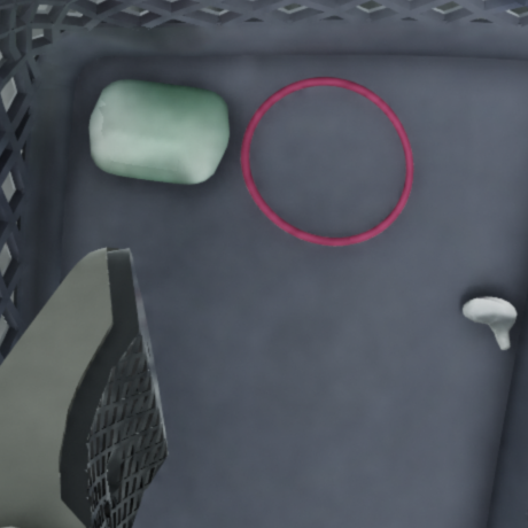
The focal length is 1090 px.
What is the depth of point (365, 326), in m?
0.284
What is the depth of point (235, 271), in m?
0.280
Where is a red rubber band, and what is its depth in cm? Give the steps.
Pixel: (335, 240)
Endpoints: (241, 161), (412, 161)
Span in the image = 412 − 241 = 171 px
Actual span ≈ 4.3 cm
Depth = focal length × actual span ÷ span in the image = 1090 × 4.3 ÷ 171 = 27.4 cm
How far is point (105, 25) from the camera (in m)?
0.249
